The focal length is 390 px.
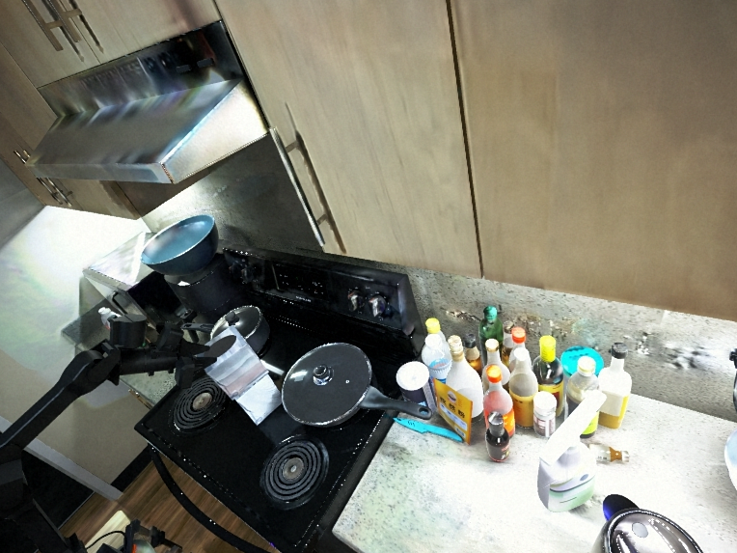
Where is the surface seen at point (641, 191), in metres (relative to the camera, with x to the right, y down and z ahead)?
(0.260, -0.081, 0.366)

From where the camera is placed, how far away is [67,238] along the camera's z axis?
174.4 cm

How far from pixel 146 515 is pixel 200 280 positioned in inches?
58.08

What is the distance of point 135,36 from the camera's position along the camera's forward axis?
24.05 inches

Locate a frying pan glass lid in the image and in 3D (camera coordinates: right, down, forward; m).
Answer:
(328, 371), at (-0.109, 0.258, 1.052)

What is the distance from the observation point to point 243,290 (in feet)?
5.013

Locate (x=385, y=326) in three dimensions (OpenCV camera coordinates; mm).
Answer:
(48, 141, 1089)

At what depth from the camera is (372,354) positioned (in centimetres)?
120.1

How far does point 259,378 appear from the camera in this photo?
42.42 inches

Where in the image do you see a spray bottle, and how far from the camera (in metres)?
(558, 490), 0.737 metres

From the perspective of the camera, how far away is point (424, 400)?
1009 mm

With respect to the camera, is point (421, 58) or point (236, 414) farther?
point (236, 414)

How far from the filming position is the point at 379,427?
1.022 meters

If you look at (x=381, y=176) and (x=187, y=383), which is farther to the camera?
(x=187, y=383)

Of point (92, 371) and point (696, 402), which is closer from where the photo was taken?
point (92, 371)

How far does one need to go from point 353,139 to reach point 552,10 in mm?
263

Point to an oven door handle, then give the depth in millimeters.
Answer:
[153,455], 1231 millimeters

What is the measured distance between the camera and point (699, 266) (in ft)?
1.254

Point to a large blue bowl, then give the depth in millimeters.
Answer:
(193, 234), 1538 millimeters

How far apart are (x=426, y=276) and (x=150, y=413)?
1.015 metres

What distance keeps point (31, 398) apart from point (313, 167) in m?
1.976
